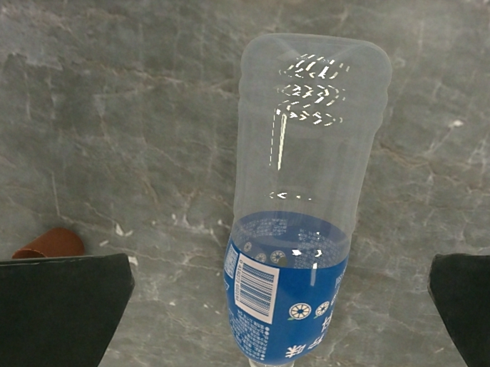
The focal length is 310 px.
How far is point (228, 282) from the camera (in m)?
0.16
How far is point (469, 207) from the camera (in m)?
0.19
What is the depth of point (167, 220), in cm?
20.8
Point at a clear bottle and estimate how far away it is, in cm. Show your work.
Pixel: (276, 255)
Edge pixels: (233, 206), (355, 216)
Apparent size = √((355 − 233)² + (216 − 206)²) = 122 px
True size ≈ 5.9 cm
Depth = focal length × true size ÷ apparent size = 310 × 5.9 ÷ 122 = 15.0 cm
